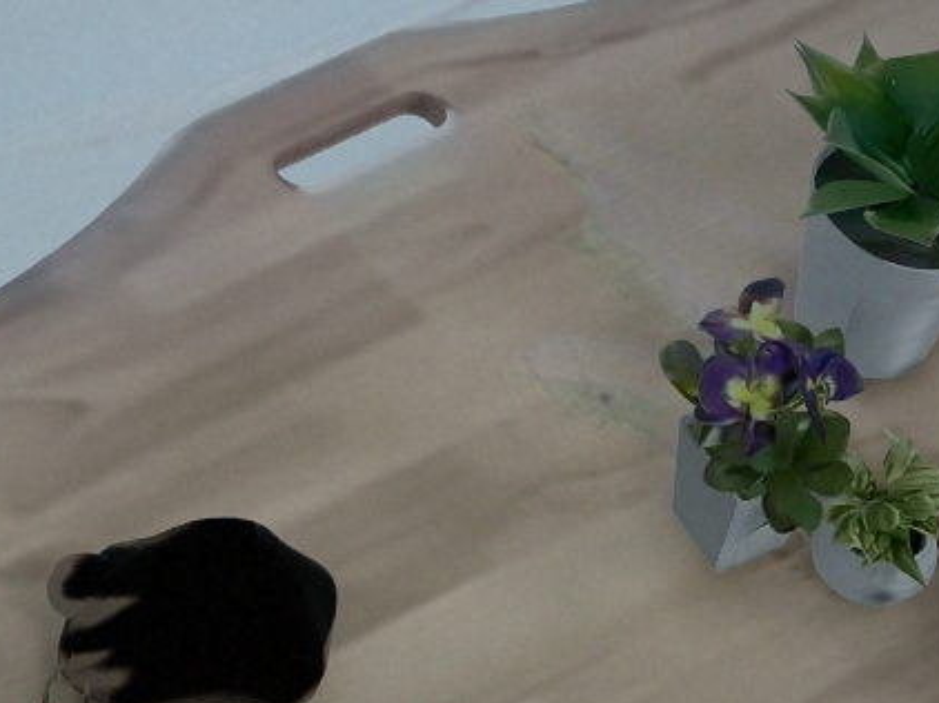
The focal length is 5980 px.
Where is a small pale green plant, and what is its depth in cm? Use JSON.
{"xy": [895, 532], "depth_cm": 313.3}
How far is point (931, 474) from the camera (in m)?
3.15
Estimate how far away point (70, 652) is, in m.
3.01
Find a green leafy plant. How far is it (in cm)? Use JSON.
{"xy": [873, 190], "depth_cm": 324.2}
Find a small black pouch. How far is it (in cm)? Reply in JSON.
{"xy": [245, 599], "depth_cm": 300.2}
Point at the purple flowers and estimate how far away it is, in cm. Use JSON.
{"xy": [735, 426], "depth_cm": 308.5}
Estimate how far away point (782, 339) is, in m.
3.10
